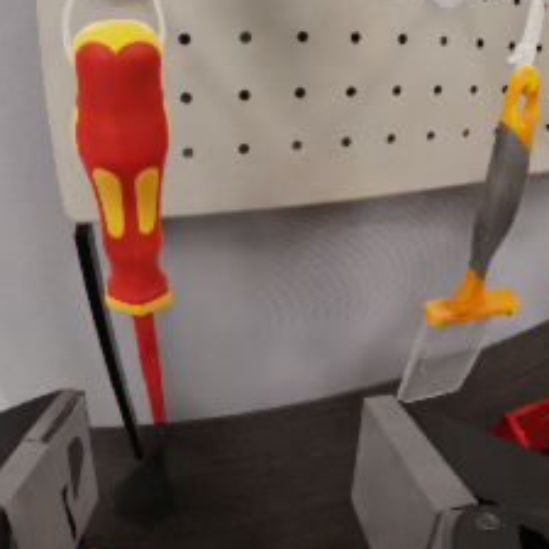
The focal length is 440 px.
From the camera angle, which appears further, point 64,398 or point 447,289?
point 447,289

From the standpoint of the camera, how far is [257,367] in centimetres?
39.6

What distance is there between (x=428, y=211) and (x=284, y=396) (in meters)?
0.229

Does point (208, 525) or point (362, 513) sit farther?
point (208, 525)

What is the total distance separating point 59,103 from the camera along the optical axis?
0.581ft

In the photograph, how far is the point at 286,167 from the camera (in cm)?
23.1

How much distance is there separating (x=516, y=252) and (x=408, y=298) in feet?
0.439

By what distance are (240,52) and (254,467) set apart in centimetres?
34.9

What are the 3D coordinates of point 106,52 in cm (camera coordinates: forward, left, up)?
(9.4, 4.3, 5.5)

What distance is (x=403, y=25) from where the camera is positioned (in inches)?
7.73

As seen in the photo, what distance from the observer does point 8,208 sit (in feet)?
0.793

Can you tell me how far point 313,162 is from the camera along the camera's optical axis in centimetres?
23.4

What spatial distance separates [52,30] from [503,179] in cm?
21.9

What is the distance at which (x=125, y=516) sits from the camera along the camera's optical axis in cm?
32.9

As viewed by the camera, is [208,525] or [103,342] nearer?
[103,342]

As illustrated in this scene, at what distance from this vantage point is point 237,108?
0.203 m

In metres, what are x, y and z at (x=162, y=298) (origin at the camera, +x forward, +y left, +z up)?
(0.156, 0.040, -0.010)
